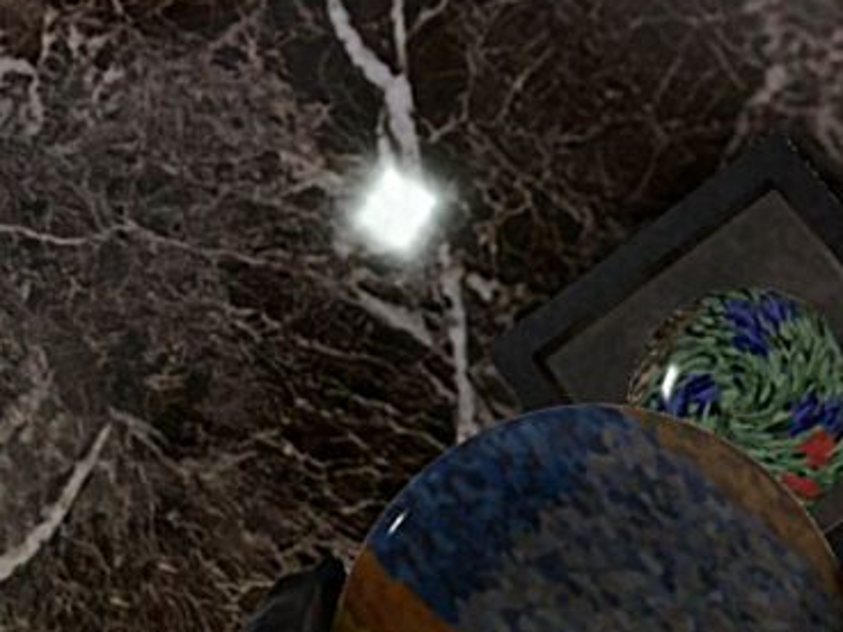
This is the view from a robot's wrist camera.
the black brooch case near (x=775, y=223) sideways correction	right by 3.8 centimeters
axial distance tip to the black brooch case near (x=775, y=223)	11.9 centimeters
